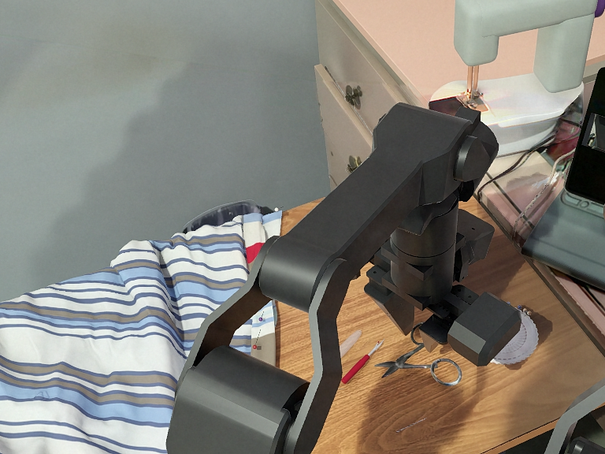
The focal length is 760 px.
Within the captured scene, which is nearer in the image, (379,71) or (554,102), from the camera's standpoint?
(554,102)

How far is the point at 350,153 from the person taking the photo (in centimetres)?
147.0

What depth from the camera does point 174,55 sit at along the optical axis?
1.471 meters

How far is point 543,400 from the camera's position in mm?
739

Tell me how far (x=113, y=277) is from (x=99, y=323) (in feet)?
0.234

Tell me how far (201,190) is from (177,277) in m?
0.849

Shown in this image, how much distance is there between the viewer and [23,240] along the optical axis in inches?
63.71

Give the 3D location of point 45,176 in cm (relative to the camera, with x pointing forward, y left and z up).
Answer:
(153.7, 51.2, 10.0)

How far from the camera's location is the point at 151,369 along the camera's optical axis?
0.780m

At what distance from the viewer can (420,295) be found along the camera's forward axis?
0.669 metres

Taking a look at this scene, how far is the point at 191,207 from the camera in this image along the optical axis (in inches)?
68.61

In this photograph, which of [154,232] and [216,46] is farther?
[154,232]

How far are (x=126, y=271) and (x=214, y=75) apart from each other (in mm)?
755

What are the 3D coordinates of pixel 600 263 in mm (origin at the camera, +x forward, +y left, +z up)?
(850, -341, -42)

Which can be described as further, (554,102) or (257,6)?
(257,6)

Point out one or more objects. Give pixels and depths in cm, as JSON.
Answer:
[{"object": "small metal scissors", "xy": [402, 358], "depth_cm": 78.8}]

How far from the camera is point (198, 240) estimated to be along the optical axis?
0.910 m

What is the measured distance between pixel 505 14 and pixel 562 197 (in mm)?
233
